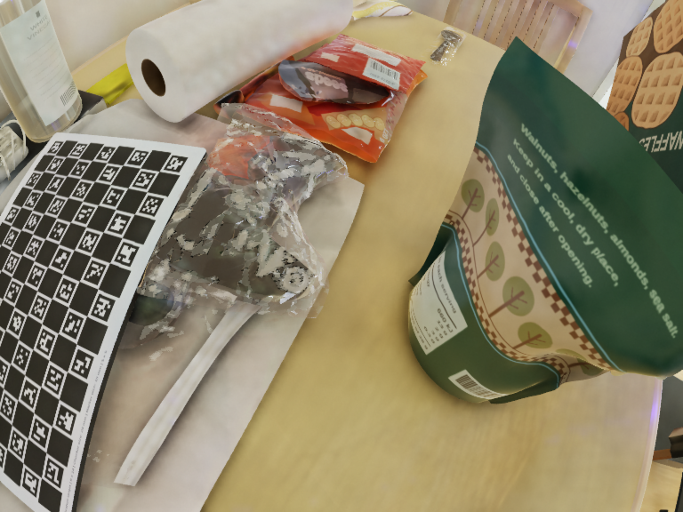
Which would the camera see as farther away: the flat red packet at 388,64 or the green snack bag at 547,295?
flat red packet
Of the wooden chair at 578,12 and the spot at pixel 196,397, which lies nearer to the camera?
spot at pixel 196,397
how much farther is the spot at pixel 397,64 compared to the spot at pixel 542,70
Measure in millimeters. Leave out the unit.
242
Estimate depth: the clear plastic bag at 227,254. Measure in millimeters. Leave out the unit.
206
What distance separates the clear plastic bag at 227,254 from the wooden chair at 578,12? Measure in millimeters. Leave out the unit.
1330
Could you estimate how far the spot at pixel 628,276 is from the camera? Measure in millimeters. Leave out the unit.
95
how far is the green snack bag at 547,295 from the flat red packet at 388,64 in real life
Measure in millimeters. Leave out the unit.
307
